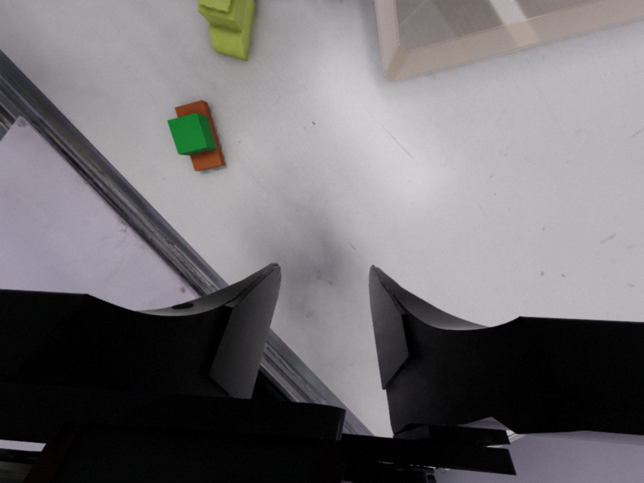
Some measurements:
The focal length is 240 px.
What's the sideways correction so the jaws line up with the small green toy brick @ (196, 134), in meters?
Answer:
Left by 0.133m
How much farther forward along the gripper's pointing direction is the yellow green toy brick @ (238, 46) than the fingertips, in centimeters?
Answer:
~20.1cm
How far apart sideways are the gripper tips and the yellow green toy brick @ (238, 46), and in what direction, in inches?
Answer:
Left by 3.7in
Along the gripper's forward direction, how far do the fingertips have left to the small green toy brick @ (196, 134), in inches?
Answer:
~5.6in
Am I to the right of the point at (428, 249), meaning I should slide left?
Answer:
No
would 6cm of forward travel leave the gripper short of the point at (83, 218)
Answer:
Yes
